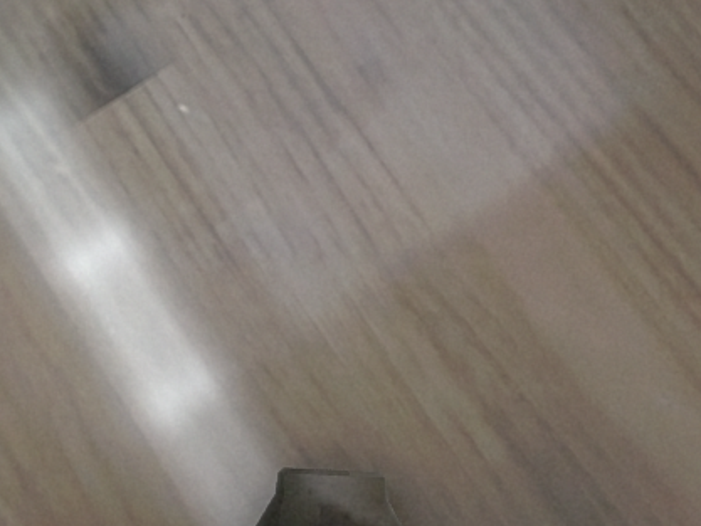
Query: Range to the surface at (x=26, y=71)? I need it in cm.
Result: 17.0
Query: Compute the depth of the surface at (x=585, y=276) in camera coordinates. I need it in cm.
Result: 17.8
Query: Could you estimate how far the surface at (x=131, y=187) is from the camera? I need it in cm.
Result: 16.9
Query: Is the surface at (x=666, y=170) less than 9 centimetres from the camera?
Result: No
Query: what's the real distance the surface at (x=286, y=54) to the surface at (x=26, y=71)
I need it in cm.
Result: 6.2
Query: The surface at (x=419, y=291) is how far from the camera? I need it in cm.
Result: 17.3
